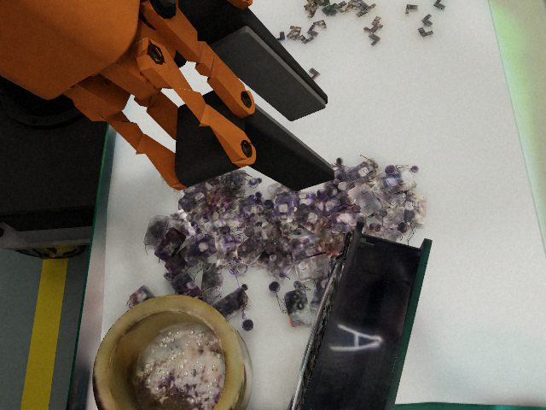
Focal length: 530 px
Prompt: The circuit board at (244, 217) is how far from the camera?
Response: 15.8 inches from the camera.

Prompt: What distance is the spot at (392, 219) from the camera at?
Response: The spot at (392, 219) sits about 15.2 inches away.

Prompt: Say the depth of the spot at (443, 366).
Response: Depth: 13.5 inches.

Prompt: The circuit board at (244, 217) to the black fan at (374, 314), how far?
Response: It comes to 6.8 inches.

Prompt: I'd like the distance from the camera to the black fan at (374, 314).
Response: I'd say 9.7 inches.

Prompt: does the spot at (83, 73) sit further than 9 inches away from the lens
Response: No.

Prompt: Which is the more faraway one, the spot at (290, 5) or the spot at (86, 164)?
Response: The spot at (86, 164), I'd say.

